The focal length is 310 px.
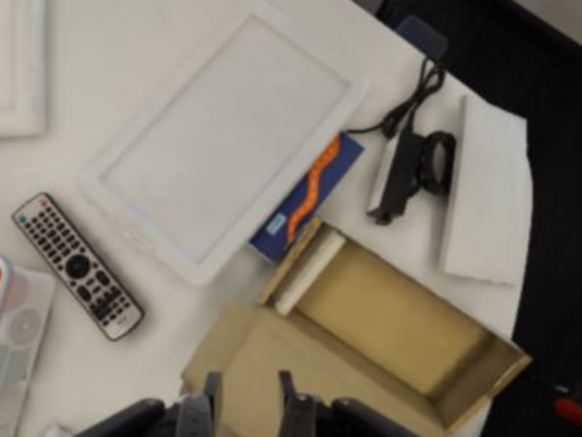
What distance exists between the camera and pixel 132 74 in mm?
415

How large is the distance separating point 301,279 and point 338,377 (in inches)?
4.60

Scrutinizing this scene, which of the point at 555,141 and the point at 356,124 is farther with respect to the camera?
the point at 555,141

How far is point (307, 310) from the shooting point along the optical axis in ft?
1.271

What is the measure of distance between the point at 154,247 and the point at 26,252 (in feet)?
0.612

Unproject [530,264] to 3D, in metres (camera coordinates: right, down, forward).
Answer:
(0.910, 0.182, 1.282)

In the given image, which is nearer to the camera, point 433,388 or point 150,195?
point 150,195

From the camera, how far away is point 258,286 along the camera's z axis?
388mm

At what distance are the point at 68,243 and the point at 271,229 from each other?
248 mm

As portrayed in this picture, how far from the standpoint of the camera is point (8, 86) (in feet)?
1.231

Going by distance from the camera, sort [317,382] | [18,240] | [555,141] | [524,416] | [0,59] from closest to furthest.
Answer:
[317,382] → [18,240] → [0,59] → [524,416] → [555,141]

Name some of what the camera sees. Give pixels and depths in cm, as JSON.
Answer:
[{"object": "black power adapter cable", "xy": [428, 181], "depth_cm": 40.2}, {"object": "white lid", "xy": [247, 89], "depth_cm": 38.1}, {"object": "remote control", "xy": [63, 247], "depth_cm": 34.1}, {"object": "white slab", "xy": [484, 207], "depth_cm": 42.3}]

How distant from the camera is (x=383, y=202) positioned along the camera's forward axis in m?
0.382

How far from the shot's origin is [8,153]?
1.219ft

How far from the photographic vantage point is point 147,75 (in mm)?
418

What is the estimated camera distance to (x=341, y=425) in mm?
124

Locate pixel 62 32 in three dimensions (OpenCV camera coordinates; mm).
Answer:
(-328, -264, 412)

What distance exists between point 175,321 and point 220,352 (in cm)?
9.2
